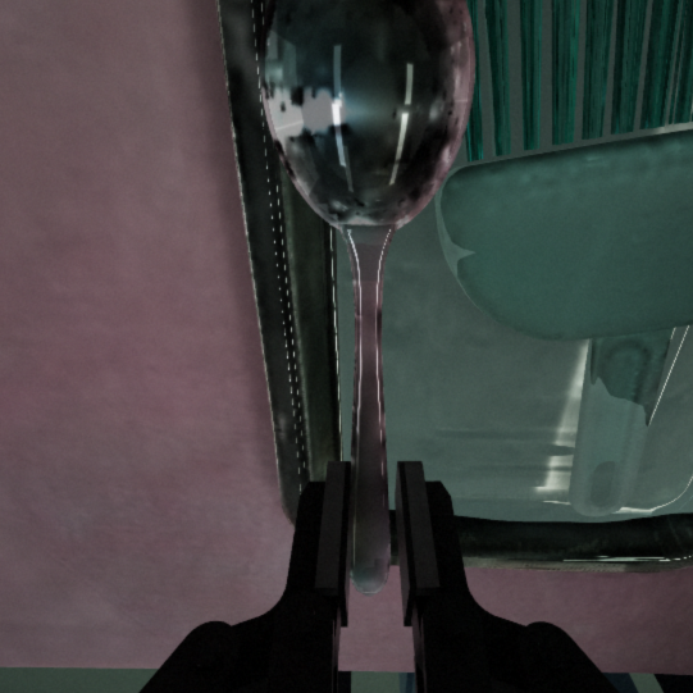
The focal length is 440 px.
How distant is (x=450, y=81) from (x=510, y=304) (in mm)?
67

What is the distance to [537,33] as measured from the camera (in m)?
0.11

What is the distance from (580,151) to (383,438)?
9.1 cm

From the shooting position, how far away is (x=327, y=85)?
0.08 metres

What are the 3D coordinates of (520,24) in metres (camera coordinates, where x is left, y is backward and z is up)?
(-0.041, -0.110, 0.075)

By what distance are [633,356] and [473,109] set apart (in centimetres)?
9.0

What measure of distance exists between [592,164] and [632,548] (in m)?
0.15

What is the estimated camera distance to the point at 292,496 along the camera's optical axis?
157mm

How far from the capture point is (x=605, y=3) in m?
0.10

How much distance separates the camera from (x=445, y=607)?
8.4 cm

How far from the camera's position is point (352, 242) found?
0.10m

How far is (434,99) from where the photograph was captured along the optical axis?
0.272 feet

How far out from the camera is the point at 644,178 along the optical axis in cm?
11.7

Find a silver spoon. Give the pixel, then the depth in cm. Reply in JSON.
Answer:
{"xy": [370, 19], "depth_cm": 7.8}

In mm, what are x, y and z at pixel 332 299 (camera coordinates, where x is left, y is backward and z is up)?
(4, -144, 14)

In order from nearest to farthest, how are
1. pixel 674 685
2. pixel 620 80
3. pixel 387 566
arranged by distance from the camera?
pixel 620 80, pixel 387 566, pixel 674 685

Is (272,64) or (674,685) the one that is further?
(674,685)

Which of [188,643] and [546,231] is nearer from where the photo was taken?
[188,643]
